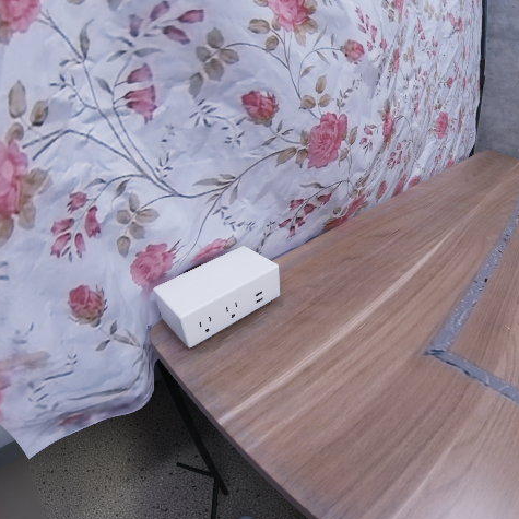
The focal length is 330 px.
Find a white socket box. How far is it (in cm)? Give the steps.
Location: (219, 291)
Edges: (165, 321), (277, 265)
Size in pixels = √((277 − 165)² + (321 − 265)²) = 125 px
Real size ≈ 14.8 cm
Distance = focal length × real size / size in pixels = 330 × 14.8 / 125 = 39.1 cm
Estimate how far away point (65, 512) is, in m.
0.768
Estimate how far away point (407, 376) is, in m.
0.308
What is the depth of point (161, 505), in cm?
85.6
